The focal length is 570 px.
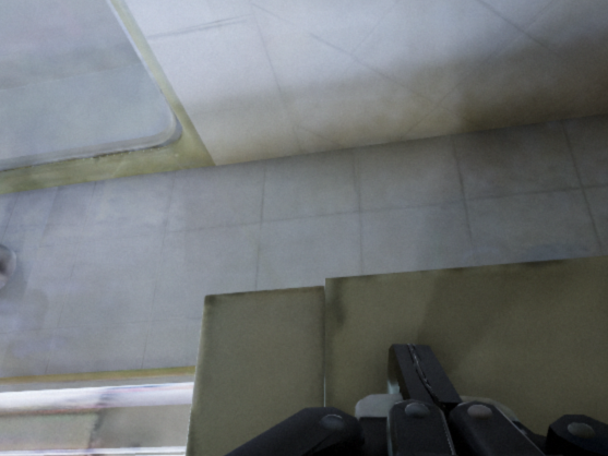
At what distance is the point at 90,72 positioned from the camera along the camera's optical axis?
733 mm

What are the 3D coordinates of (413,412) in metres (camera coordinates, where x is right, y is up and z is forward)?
(0.022, -0.038, 0.116)

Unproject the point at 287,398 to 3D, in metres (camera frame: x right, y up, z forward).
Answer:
(-0.005, -0.055, 0.181)

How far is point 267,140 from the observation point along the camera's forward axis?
64.2 cm

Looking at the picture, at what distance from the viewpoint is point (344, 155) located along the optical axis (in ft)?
2.11

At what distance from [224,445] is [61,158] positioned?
62.6 centimetres

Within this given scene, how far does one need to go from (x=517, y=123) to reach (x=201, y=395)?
52.3 cm

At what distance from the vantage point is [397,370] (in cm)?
14.6

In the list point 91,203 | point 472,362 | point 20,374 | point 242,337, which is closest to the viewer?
point 472,362

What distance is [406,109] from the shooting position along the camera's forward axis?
597mm

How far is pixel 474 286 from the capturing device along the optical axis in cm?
18.6

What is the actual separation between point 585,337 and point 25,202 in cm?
70.9

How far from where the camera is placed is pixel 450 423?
119 millimetres

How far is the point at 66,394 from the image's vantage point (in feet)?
1.87

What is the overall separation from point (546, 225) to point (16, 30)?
68.4cm

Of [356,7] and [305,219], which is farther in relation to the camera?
[305,219]

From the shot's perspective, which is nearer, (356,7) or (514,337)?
(514,337)

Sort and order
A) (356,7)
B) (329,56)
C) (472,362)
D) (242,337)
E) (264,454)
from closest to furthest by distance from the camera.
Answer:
(264,454)
(472,362)
(242,337)
(356,7)
(329,56)

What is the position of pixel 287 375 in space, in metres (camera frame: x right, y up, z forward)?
(-0.005, -0.048, 0.186)

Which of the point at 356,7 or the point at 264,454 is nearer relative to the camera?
the point at 264,454

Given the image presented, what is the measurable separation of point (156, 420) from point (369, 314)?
0.47 meters

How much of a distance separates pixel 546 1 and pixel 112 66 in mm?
508

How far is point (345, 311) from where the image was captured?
0.19 m
